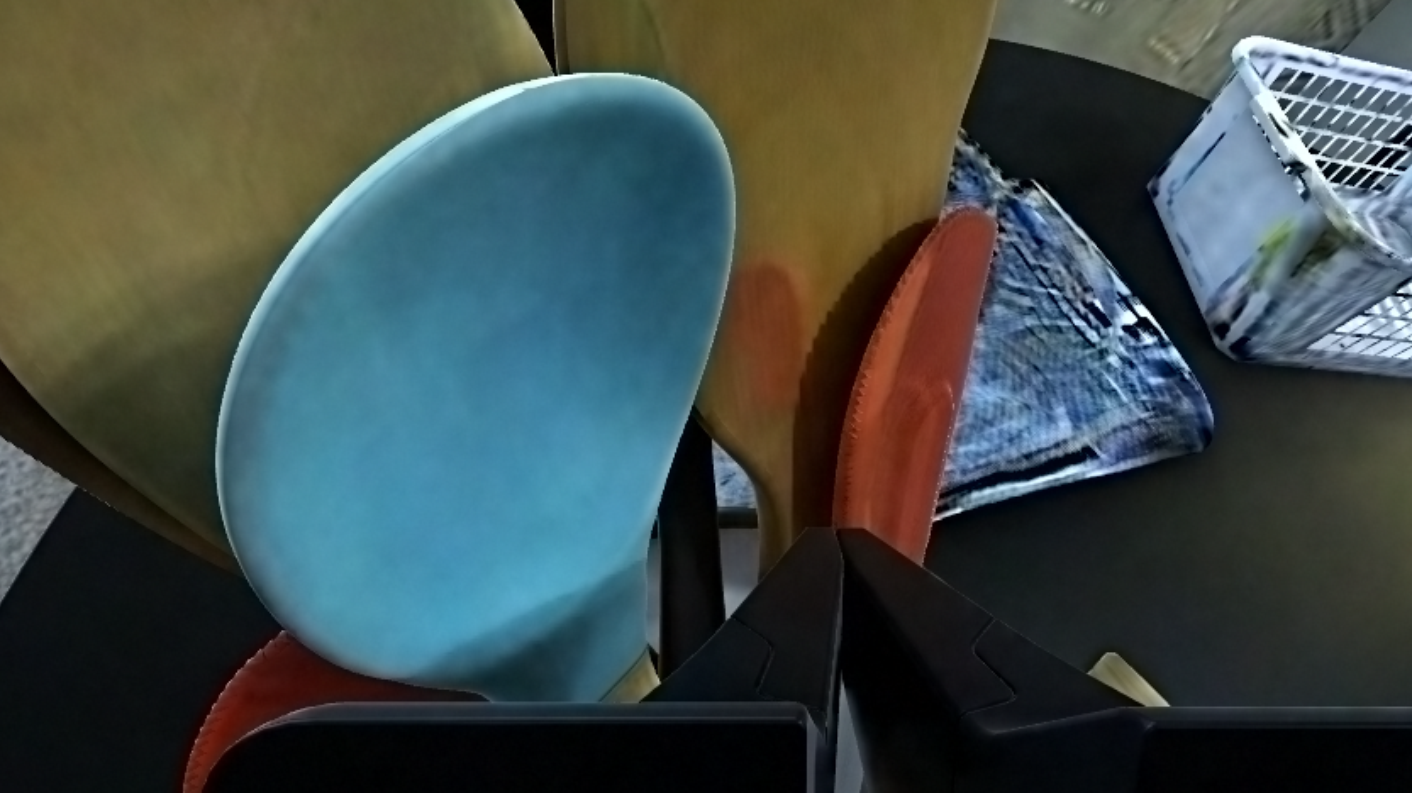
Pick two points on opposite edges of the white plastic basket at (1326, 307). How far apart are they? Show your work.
Actual size ≈ 21.5 cm
Edge pixels: (1378, 374), (1408, 71)
Size in the image = √((1408 − 1378)² + (374 − 71)²) = 304 px
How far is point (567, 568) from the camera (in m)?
0.105
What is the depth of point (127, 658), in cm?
25.8
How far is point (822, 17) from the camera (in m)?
0.108
